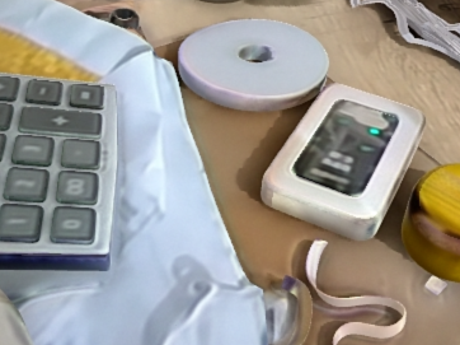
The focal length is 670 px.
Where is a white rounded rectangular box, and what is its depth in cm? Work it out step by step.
Position in the image: (351, 138)
Edges: (291, 133), (400, 184)
Size in the image = √((400 - 291)² + (184 - 133)²) = 120 px
Actual size ≈ 6.2 cm
Depth = focal length · actual size / size in the image = 670 · 6.2 / 120 = 34.6 cm
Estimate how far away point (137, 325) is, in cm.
26.3
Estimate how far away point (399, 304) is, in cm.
28.4
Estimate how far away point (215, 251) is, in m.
0.30
